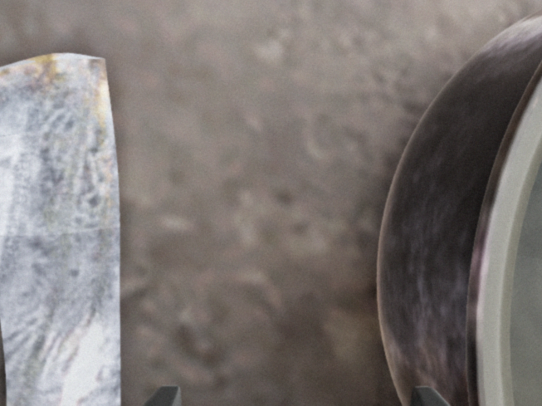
The forward offset of the spot at (17, 190) from the gripper's fingertips along the gripper's pointing direction is 7.3 cm.
The approach-axis offset between the TCP and the spot at (531, 346) is 7.7 cm.
In the pointing direction, the distance still to close between the jaws and the spot at (48, 302) is 6.3 cm.
To line the gripper up with the spot at (17, 190), it should move 6.8 cm left and 0.2 cm up.
The lateral shift required before the jaws line up with the spot at (48, 302) is 6.1 cm left.
Measured sideways from the fingers, the position of the spot at (531, 346) is 6.8 cm right.
